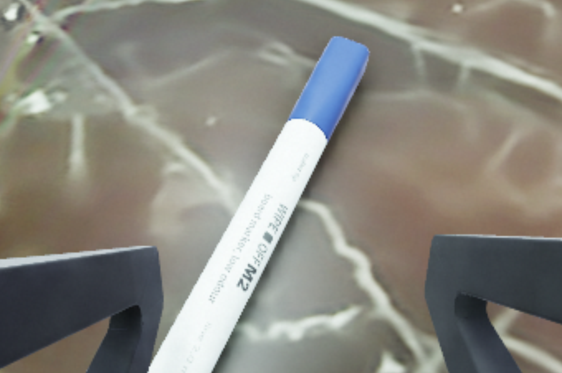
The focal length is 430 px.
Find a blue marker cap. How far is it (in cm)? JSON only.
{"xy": [339, 53], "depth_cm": 15.3}
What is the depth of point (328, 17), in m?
0.182
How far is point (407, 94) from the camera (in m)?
0.167
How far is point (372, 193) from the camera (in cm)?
15.0
